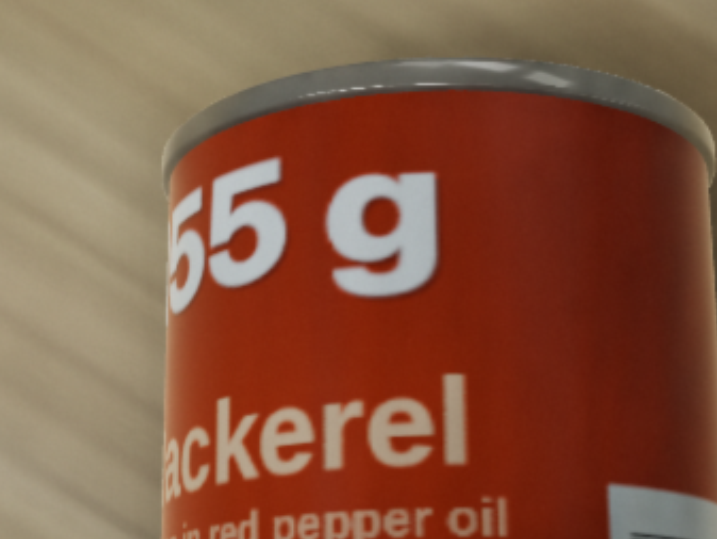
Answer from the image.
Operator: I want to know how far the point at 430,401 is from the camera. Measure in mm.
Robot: 135 mm
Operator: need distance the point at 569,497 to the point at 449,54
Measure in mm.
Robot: 74 mm
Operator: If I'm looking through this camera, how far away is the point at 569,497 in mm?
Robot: 134 mm
